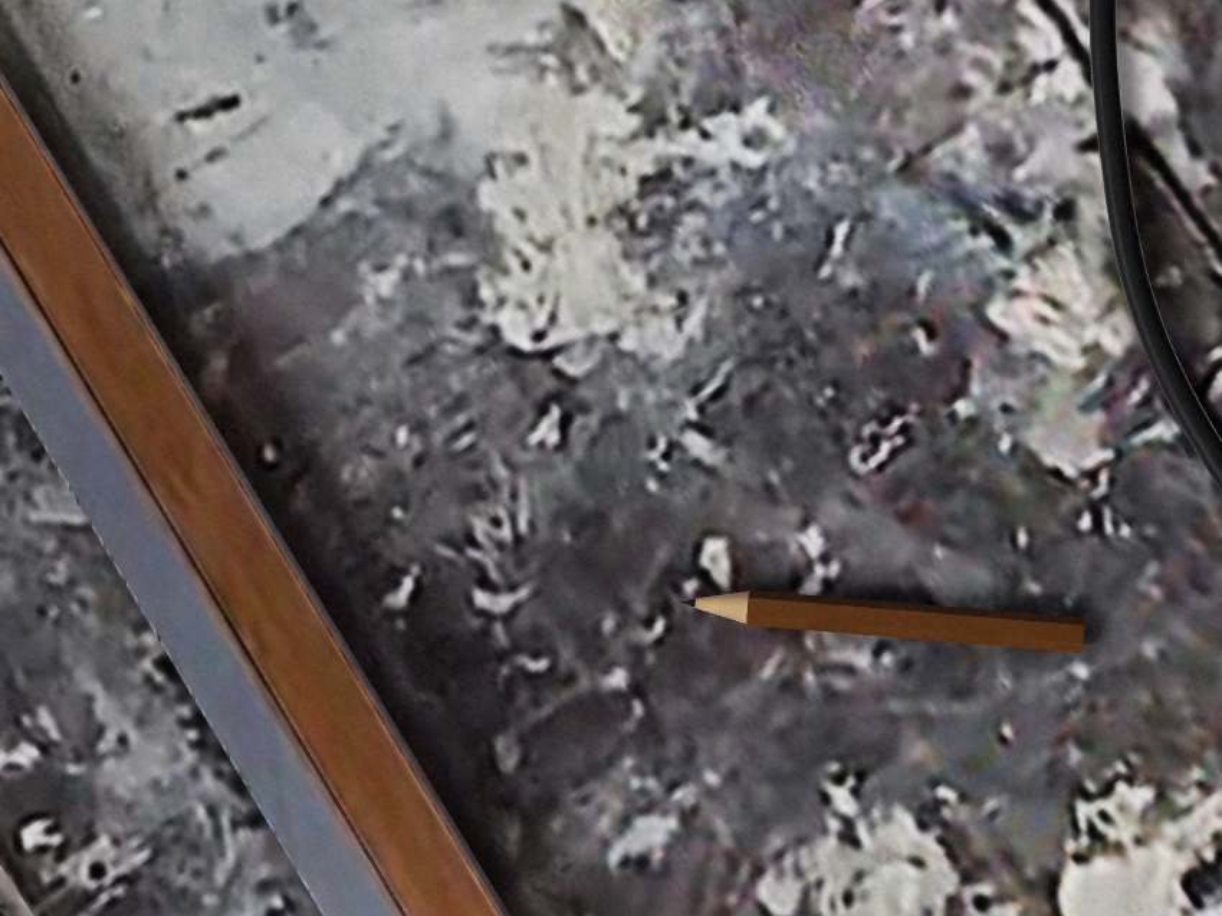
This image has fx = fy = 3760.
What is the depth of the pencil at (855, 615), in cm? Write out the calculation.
Physical span ≈ 8.5 cm
Endpoints: (677, 601), (1083, 635)
Span in pixels = sqrt((1083 - 677)^2 + (635 - 601)^2) = 407 px
Distance from the camera = focal length * physical span / span in pixels = 3760 * 8.5 / 407 = 78.5 cm
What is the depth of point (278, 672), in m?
0.77
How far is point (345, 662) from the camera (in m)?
0.77
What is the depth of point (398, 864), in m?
0.77
